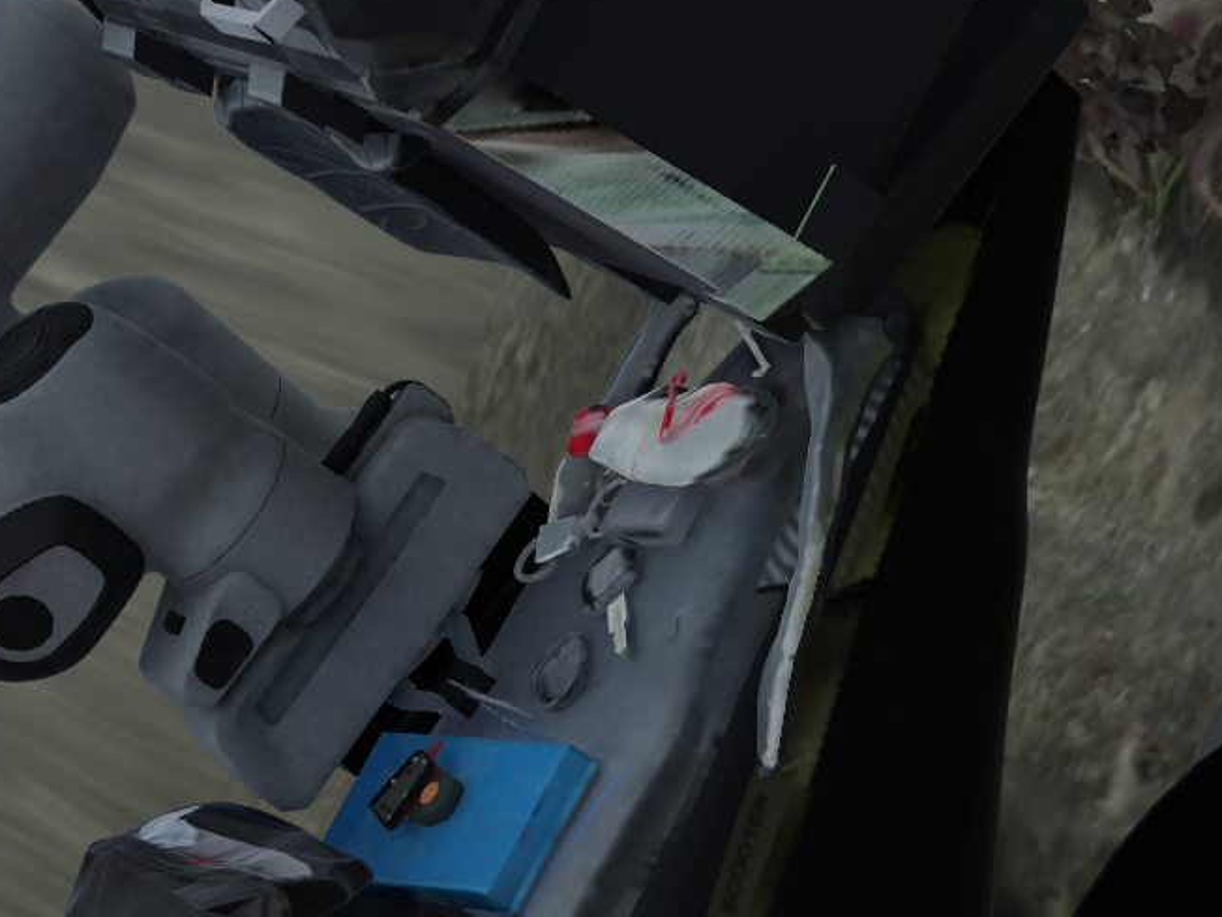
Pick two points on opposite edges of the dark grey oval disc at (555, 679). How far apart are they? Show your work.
True size ≈ 4.0 cm
Opposite edges: (538, 706), (584, 637)
Size in the image = √((584 - 538)² + (706 - 637)²) = 83 px
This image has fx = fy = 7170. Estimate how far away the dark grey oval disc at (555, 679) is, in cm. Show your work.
Depth = focal length · true size / size in the image = 7170 · 4.0 / 83 = 345.5 cm
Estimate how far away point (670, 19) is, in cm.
315.7
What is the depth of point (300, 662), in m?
3.406
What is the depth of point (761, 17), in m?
3.176
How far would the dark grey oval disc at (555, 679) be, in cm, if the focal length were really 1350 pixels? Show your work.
Depth = focal length · true size / size in the image = 1350 · 4.0 / 83 = 65.1 cm
